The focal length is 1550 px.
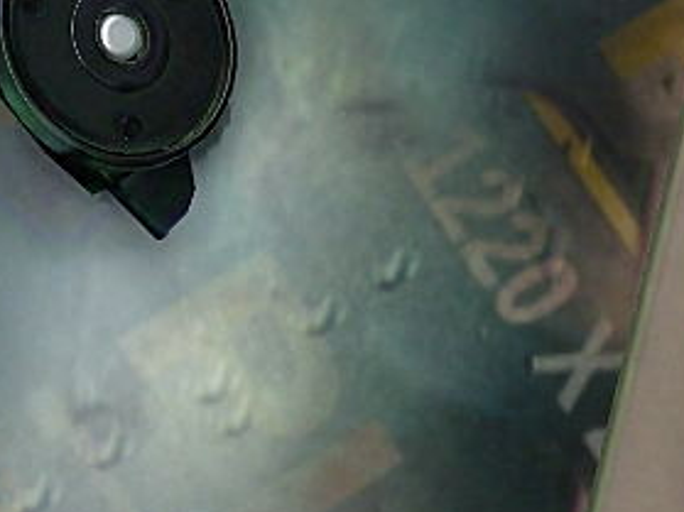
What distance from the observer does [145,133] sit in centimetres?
25.7

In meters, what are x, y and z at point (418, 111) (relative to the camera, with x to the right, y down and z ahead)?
(0.013, -0.025, 0.274)

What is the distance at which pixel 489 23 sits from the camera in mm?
278

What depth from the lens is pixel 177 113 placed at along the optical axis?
0.261 metres

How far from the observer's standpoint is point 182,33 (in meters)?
0.264

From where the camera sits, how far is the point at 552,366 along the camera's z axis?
267mm

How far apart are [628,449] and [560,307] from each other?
1.06 inches

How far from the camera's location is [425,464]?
262 millimetres

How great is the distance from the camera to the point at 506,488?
0.262 m

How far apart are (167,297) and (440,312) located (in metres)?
0.047

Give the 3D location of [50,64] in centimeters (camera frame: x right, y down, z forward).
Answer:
(-4.7, -3.1, 24.9)

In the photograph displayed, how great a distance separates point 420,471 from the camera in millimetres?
262

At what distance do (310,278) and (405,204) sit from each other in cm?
2.1

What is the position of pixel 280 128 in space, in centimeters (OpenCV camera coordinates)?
(-1.1, -2.2, 27.1)

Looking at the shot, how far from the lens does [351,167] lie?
10.67 inches
